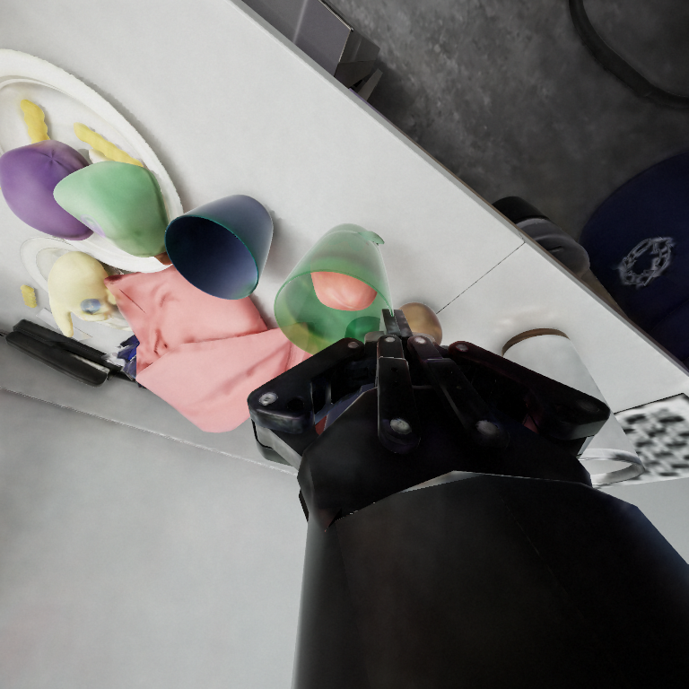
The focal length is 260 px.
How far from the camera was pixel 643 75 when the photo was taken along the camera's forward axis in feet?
2.387

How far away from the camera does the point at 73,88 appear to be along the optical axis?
198 mm

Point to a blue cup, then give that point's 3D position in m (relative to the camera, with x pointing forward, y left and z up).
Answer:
(218, 260), at (0.267, 0.128, 0.085)

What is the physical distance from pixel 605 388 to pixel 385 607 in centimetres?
53.2

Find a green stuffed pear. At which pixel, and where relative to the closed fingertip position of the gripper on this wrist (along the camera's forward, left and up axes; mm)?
(138, 203), offset (45, 199, 103)

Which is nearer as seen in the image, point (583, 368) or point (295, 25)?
point (295, 25)

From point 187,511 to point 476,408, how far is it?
2.096 ft

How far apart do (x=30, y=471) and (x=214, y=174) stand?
589mm

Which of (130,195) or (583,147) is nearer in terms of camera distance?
(130,195)

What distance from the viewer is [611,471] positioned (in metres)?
0.263

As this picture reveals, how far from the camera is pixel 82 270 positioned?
11.66 inches

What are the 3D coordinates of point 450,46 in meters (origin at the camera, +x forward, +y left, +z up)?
(0.736, -0.297, 0.832)

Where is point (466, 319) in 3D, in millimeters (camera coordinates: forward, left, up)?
(335, -155, 31)

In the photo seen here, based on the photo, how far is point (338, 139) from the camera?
0.700 feet

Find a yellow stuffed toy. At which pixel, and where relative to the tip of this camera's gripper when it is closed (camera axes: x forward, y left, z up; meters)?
(84, 283), offset (0.132, 0.329, 0.056)

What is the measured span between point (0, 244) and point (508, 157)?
1.261 meters

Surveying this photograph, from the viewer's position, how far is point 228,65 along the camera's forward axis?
19.0 cm

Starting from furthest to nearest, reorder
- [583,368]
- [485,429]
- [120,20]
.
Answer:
1. [583,368]
2. [120,20]
3. [485,429]

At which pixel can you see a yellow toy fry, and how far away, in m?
(110, 152), 0.234 m

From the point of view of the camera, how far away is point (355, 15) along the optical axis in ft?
2.361

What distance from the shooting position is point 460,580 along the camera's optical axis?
0.034 meters
